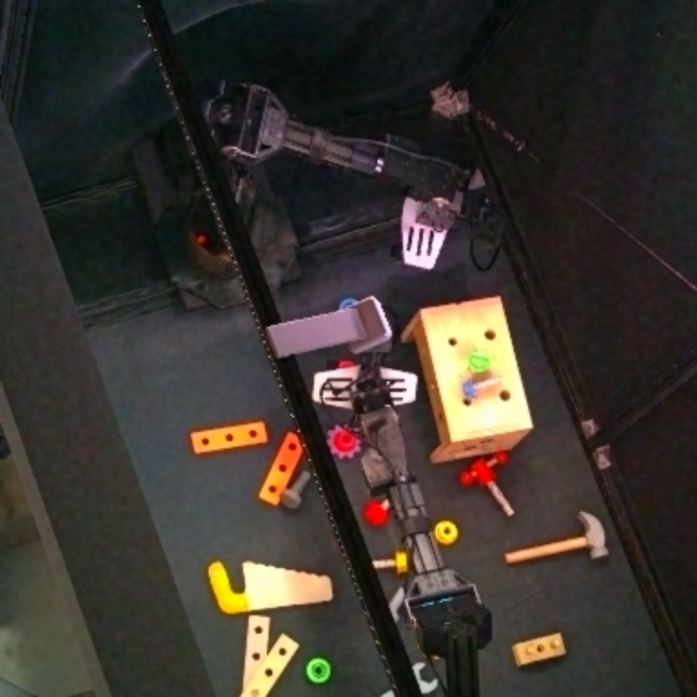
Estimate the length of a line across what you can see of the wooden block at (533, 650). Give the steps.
Actual size: about 7.0 cm
Endpoints: (515, 655), (562, 643)
Size in pixels = sqrt((562 - 515)^2 + (655 - 643)^2) = 49 px
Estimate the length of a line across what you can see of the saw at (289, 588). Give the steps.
Actual size: about 17.4 cm
Endpoints: (212, 588), (332, 588)
Size in pixels = 332 - 212 = 120 px
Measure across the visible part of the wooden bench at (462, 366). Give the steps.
Actual size: about 23.9 cm
Endpoints: (447, 304), (484, 453)
Size in pixels = sqrt((484 - 447)^2 + (453 - 304)^2) = 154 px
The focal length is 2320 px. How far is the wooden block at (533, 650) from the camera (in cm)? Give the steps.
Distance from the camera = focal length * actual size / size in pixels = 2320 * 7.0 / 49 = 331.4 cm
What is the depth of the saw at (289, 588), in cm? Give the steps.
Distance from the camera = focal length * actual size / size in pixels = 2320 * 17.4 / 120 = 336.4 cm
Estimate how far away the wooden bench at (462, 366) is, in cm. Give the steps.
Distance from the camera = focal length * actual size / size in pixels = 2320 * 23.9 / 154 = 360.1 cm
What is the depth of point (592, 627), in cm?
346.1
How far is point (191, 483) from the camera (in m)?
3.374
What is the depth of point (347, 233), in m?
3.529
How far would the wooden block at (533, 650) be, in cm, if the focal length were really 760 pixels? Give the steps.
Distance from the camera = focal length * actual size / size in pixels = 760 * 7.0 / 49 = 108.6 cm
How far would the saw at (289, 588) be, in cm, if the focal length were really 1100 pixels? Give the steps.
Distance from the camera = focal length * actual size / size in pixels = 1100 * 17.4 / 120 = 159.5 cm
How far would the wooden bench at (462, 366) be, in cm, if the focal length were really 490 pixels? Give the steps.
Distance from the camera = focal length * actual size / size in pixels = 490 * 23.9 / 154 = 76.0 cm
